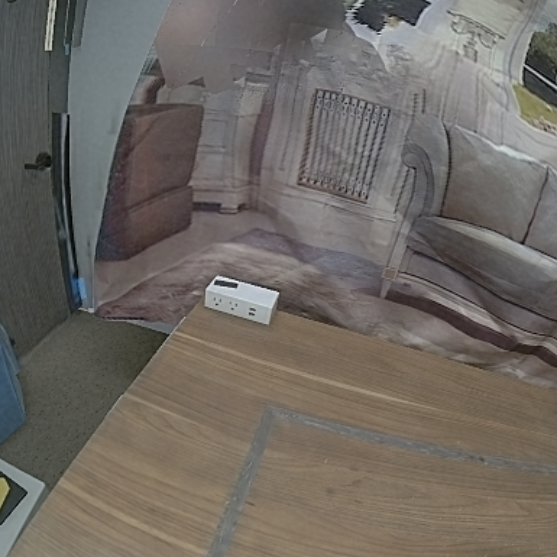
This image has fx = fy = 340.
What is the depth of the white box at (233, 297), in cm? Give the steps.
Physical span ≈ 14.6 cm
Edges: (205, 289), (275, 309)
Span in pixels = √((275 − 205)² + (309 − 289)²) = 73 px
Depth = focal length × physical span / span in pixels = 340 × 14.6 / 73 = 68.0 cm
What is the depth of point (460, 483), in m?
0.433
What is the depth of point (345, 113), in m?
0.526
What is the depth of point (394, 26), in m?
0.414
